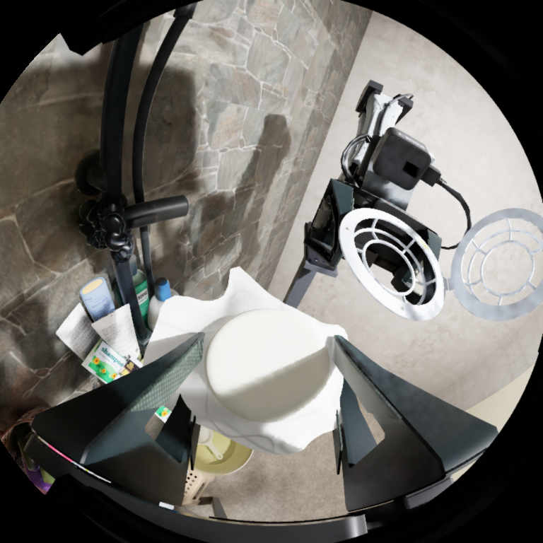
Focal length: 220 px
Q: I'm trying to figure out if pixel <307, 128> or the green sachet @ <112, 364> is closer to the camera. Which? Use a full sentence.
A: Checking pixel <307, 128> against the green sachet @ <112, 364>, the one with less depth is the green sachet @ <112, 364>.
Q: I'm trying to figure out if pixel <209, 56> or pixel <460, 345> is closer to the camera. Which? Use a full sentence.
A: Checking pixel <209, 56> against pixel <460, 345>, the one with less depth is pixel <209, 56>.
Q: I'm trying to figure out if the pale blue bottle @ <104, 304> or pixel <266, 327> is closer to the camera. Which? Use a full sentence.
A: Checking the pale blue bottle @ <104, 304> against pixel <266, 327>, the one with less depth is pixel <266, 327>.
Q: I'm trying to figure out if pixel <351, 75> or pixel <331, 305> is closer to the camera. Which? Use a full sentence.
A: Checking pixel <351, 75> against pixel <331, 305>, the one with less depth is pixel <351, 75>.
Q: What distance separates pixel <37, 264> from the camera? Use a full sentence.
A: In this image, the depth of pixel <37, 264> is roughly 179 mm.
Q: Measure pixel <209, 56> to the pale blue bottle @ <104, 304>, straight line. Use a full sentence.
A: The pale blue bottle @ <104, 304> lies at a distance from pixel <209, 56> of about 470 mm.
